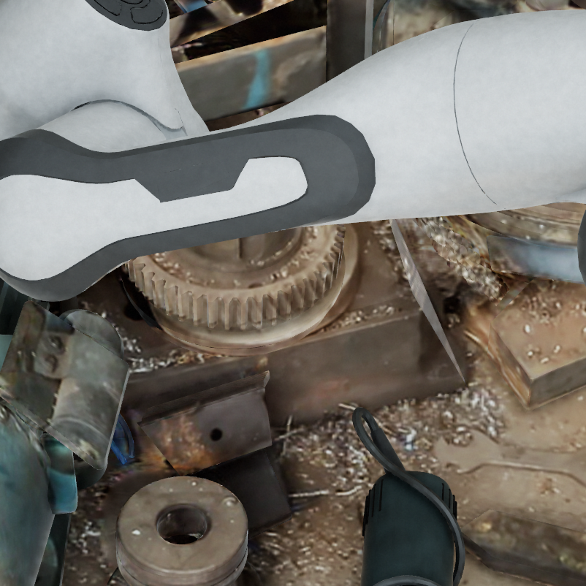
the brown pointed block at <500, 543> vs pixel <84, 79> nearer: Pixel <84, 79>.
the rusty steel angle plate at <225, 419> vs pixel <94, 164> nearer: Pixel <94, 164>.
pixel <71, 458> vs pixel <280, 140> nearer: Pixel <280, 140>.
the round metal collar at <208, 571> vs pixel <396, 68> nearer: Pixel <396, 68>.
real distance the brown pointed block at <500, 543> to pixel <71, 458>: 0.33 m.
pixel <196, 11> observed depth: 2.22 m.
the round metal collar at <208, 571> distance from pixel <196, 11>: 0.45 m.
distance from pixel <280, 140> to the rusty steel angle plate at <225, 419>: 0.49 m.
